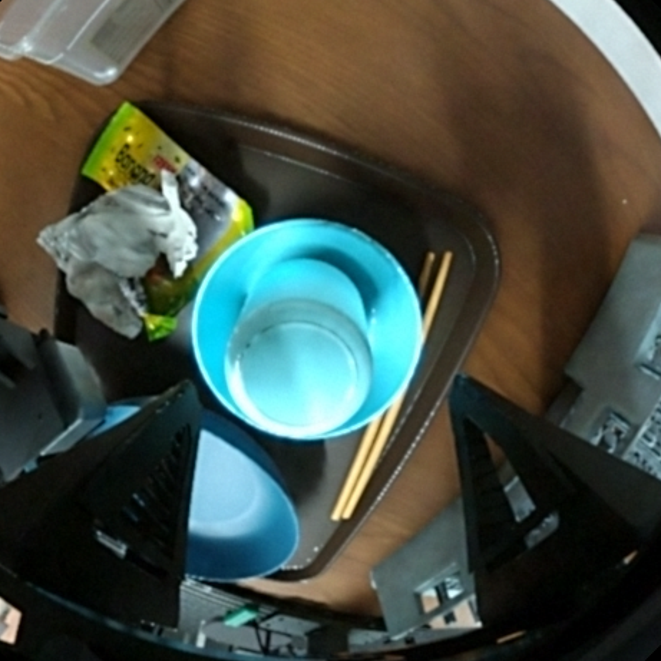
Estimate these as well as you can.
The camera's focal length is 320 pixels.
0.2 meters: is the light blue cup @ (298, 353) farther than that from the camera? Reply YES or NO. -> NO
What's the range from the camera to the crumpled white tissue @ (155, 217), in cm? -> 14.4 centimeters, roughly.
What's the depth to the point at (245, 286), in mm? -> It's about 191 millimeters away.
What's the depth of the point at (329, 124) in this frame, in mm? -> Close to 170 millimeters.
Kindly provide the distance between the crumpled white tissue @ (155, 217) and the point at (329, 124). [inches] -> About 4.7 inches.
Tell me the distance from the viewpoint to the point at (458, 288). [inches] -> It's about 8.0 inches away.
